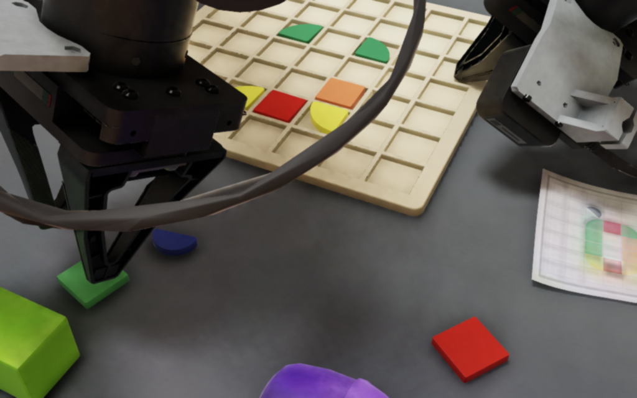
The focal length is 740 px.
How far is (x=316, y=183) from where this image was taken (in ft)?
1.373

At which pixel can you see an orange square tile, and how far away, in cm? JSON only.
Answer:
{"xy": [341, 96], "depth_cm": 47.3}

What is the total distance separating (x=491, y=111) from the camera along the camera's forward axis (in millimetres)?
381

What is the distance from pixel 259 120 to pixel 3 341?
0.211 meters

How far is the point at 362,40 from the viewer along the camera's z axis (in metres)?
0.527

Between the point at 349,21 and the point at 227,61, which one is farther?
the point at 349,21

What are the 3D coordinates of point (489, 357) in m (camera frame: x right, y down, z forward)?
(0.077, 0.071, 0.330)

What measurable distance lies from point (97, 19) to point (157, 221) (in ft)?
0.330

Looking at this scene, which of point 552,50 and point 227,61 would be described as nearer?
point 552,50

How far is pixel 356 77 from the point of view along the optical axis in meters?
0.498

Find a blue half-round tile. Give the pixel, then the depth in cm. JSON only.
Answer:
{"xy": [171, 240], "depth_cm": 38.1}

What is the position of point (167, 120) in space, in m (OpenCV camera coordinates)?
(-0.055, -0.028, 0.266)

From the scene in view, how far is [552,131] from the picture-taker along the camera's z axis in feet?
1.263

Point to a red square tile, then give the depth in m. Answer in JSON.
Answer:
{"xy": [277, 109], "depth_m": 0.462}

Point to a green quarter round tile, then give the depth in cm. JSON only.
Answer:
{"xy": [373, 53], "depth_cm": 51.1}

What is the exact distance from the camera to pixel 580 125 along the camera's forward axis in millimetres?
370

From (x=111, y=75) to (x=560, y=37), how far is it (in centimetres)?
22.8

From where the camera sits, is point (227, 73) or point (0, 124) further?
point (227, 73)

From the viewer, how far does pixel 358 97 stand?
0.473 meters

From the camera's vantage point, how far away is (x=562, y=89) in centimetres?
37.7

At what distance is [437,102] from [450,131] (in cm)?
3.6
